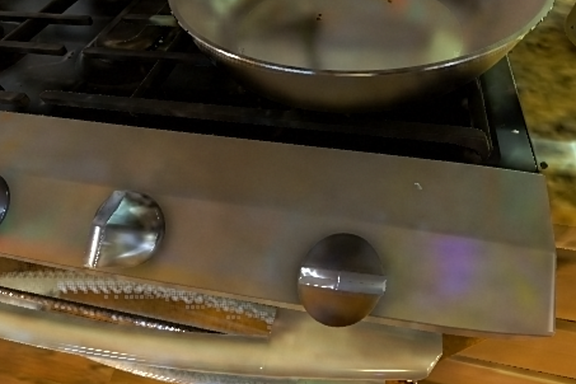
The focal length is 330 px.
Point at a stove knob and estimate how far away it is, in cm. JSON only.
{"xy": [125, 225], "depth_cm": 19.0}
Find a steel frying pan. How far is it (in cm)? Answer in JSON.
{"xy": [440, 14], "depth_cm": 28.1}
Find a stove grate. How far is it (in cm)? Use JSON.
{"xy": [169, 60], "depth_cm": 27.7}
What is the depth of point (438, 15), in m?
0.280
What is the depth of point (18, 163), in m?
0.235
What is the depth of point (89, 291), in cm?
40.0
